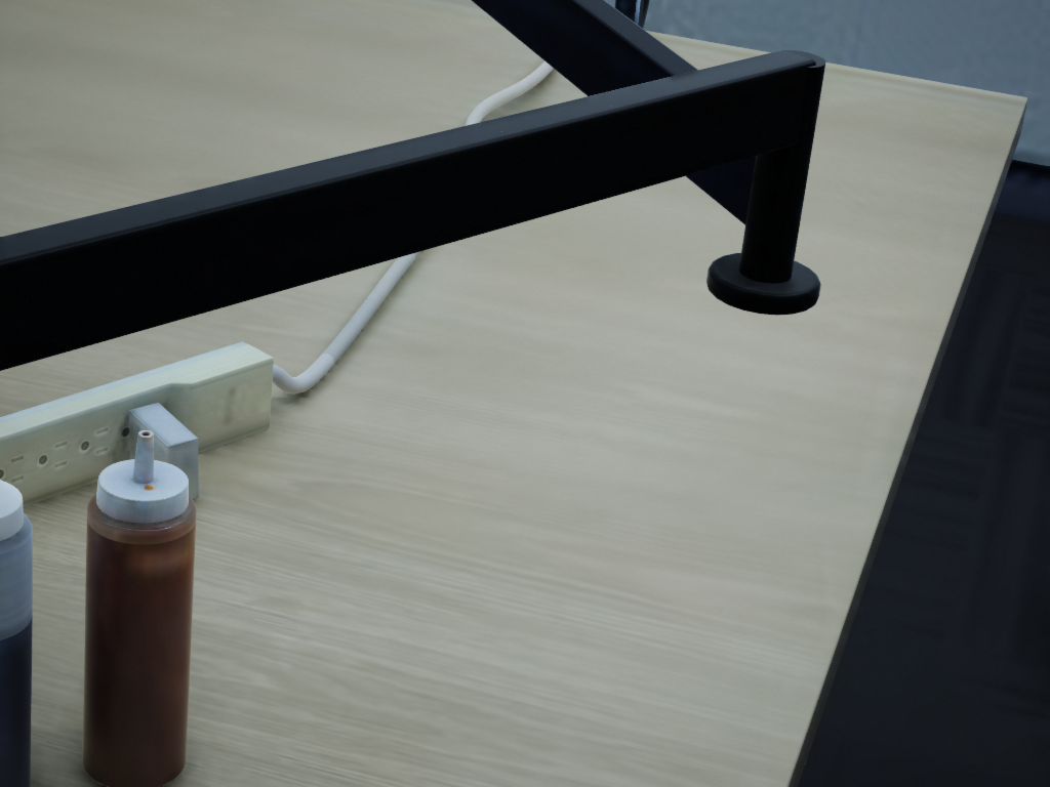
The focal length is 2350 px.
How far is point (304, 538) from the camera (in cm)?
132.2
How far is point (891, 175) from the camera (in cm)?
195.4
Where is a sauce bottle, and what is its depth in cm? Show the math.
Position in the image: (144, 675)
Edges: (85, 639), (190, 642)
Size in the image = sqrt((190 - 85)^2 + (642 - 639)^2) = 105 px
True size: about 4.7 cm
Distance from the camera = focal length * true size / size in the image = 2350 * 4.7 / 105 = 105.2 cm
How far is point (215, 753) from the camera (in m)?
1.13
